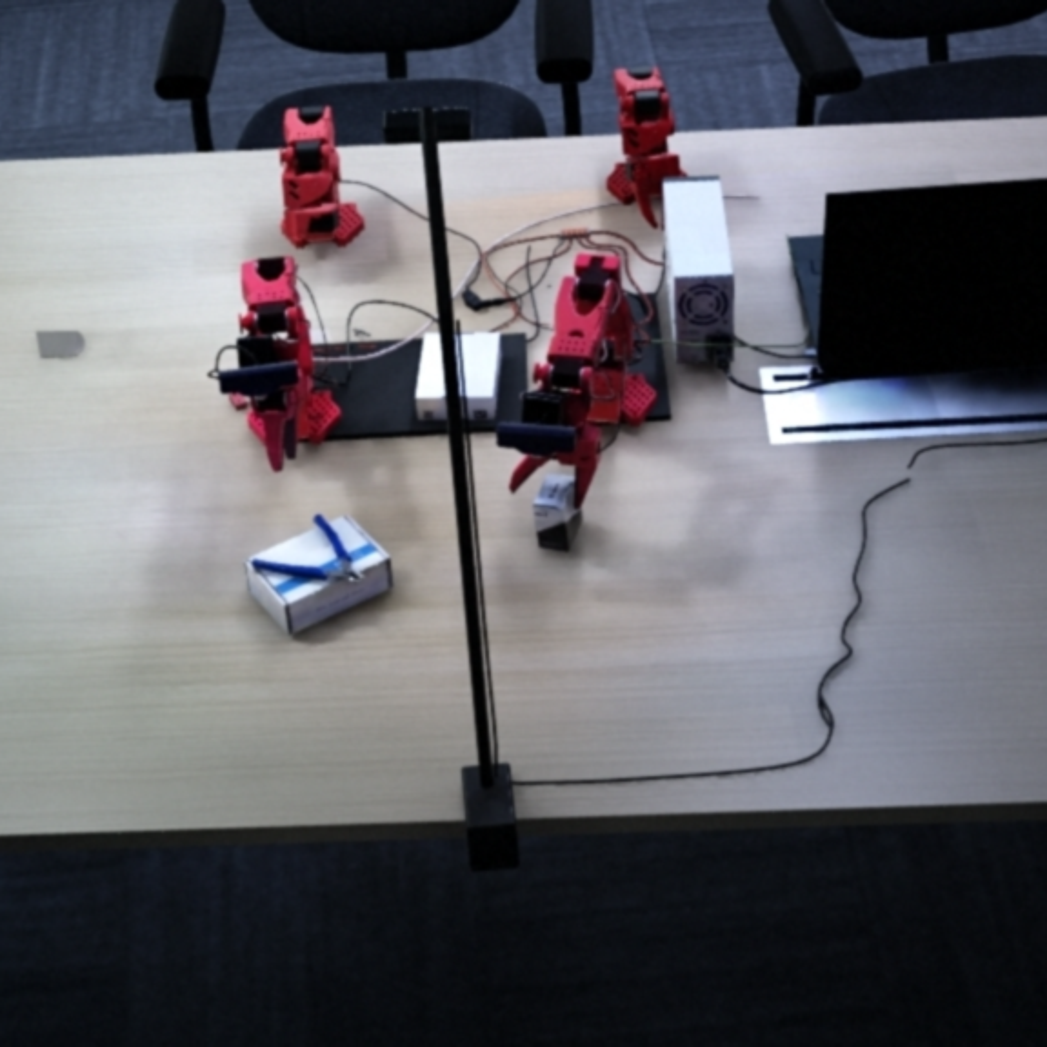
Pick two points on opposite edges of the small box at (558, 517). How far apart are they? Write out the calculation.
Real size ≈ 8.5 cm
Endpoints: (558, 474), (558, 550)
Apparent size = 550 - 474 = 76 px
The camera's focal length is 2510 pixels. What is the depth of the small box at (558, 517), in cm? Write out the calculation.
Distance from the camera = focal length * real size / apparent size = 2510 * 8.5 / 76 = 280.7 cm
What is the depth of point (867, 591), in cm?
273.6
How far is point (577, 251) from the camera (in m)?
3.277
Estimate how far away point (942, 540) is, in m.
2.795
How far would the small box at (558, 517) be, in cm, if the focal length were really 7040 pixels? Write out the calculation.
Distance from the camera = focal length * real size / apparent size = 7040 * 8.5 / 76 = 787.4 cm
